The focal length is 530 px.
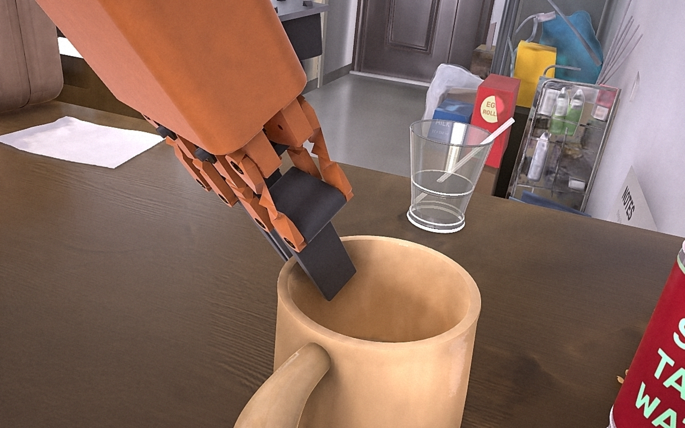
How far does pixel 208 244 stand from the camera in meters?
0.49

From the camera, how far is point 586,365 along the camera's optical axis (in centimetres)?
38.1

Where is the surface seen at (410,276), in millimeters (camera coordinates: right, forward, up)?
(35, 274, -32)

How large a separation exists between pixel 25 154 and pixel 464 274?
1.956 ft

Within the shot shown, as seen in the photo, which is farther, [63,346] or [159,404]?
[63,346]

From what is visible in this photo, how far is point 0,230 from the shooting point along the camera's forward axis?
1.560 ft

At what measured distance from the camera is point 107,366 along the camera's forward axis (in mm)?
339

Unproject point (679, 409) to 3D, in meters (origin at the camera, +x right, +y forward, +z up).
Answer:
(0.153, 0.239, -0.089)

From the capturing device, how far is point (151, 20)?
0.12 meters

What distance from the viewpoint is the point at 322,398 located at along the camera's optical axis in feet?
0.70

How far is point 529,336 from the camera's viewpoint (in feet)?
1.33

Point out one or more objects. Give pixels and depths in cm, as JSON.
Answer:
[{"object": "white paper tissue", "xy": [56, 144], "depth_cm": 66.8}, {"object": "clear glass", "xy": [433, 161], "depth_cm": 50.9}]

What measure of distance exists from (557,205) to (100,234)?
164.2 cm

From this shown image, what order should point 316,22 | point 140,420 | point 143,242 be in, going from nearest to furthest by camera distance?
1. point 316,22
2. point 140,420
3. point 143,242

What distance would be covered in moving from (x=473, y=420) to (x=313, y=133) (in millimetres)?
230

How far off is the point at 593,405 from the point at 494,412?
7.0 cm

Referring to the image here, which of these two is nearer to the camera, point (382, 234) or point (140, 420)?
point (140, 420)

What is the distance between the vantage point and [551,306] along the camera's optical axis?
1.460ft
